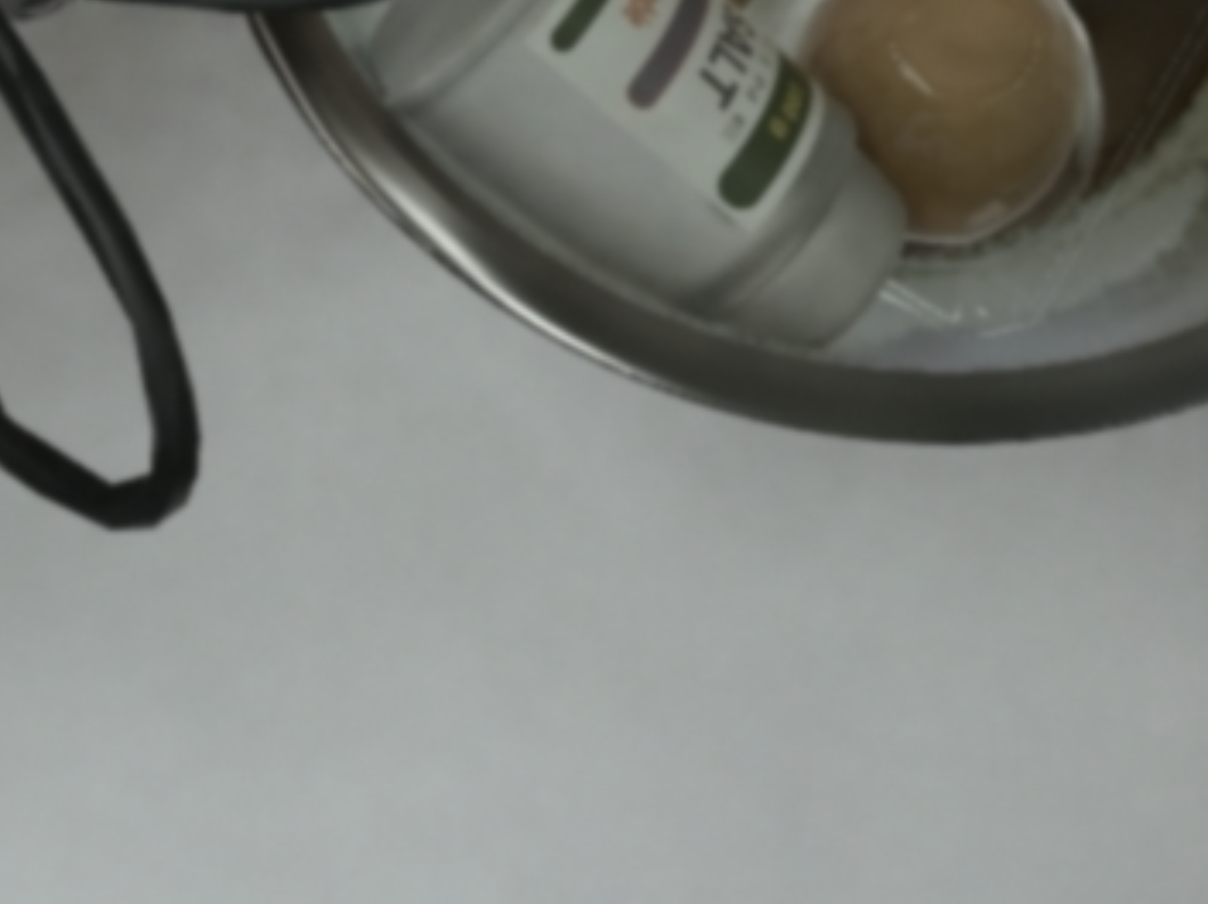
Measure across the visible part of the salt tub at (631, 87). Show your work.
Real span: about 4.0 cm
Edges: (548, 239), (755, 26)
Span in pixels = sqrt((755 - 548)^2 + (239 - 26)^2) = 297 px
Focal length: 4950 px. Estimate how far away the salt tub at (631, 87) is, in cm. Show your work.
Distance = focal length * real span / span in pixels = 4950 * 4.0 / 297 = 66.7 cm
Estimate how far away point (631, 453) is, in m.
0.776
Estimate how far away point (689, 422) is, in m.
0.778
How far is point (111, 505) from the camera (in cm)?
44.4
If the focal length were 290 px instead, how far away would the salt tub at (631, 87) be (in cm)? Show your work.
Distance = focal length * real span / span in pixels = 290 * 4.0 / 297 = 3.9 cm
